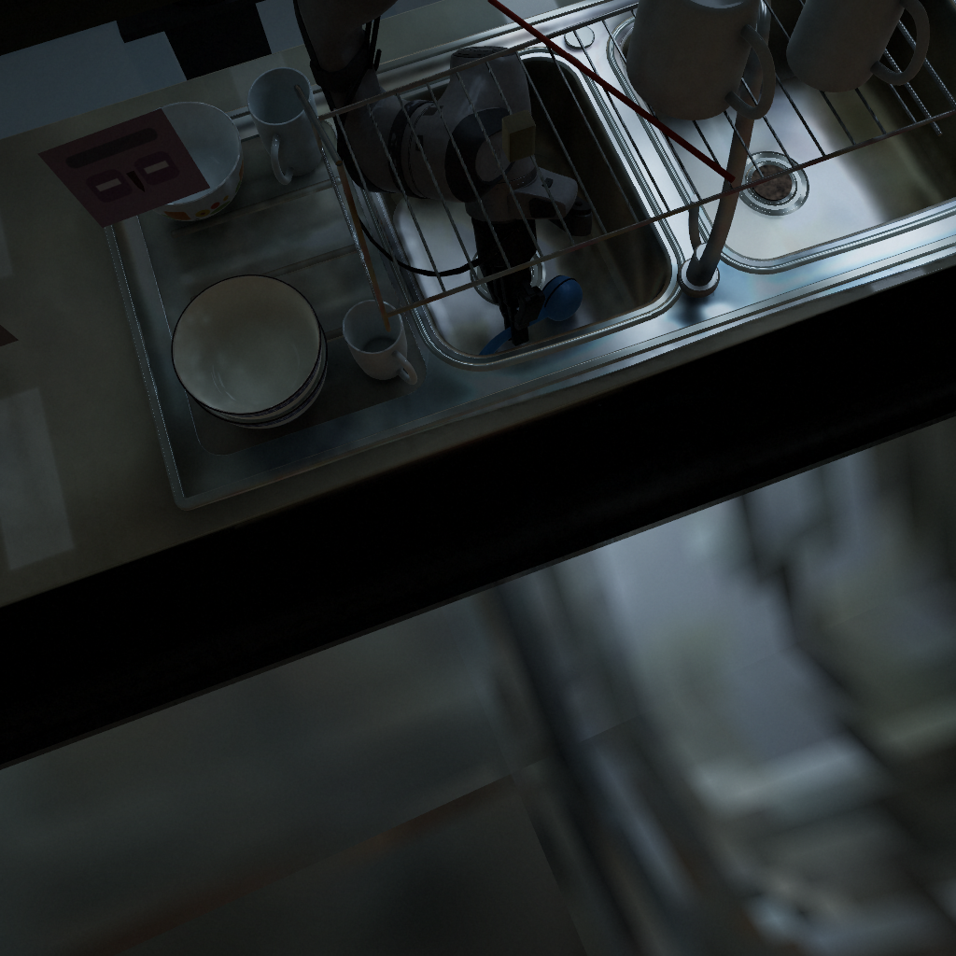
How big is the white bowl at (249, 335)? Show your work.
Real size ≈ 15.2 cm
Edge pixels: (171, 346), (320, 346)
Size in pixels = 320 − 171 = 149 px
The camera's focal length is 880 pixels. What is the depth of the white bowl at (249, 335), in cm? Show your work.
Distance = focal length × real size / size in pixels = 880 × 15.2 / 149 = 89.8 cm
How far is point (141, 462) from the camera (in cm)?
97.7
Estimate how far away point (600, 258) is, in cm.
121.7
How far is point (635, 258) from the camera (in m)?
1.117
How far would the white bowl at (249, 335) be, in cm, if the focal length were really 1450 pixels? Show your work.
Distance = focal length × real size / size in pixels = 1450 × 15.2 / 149 = 147.9 cm
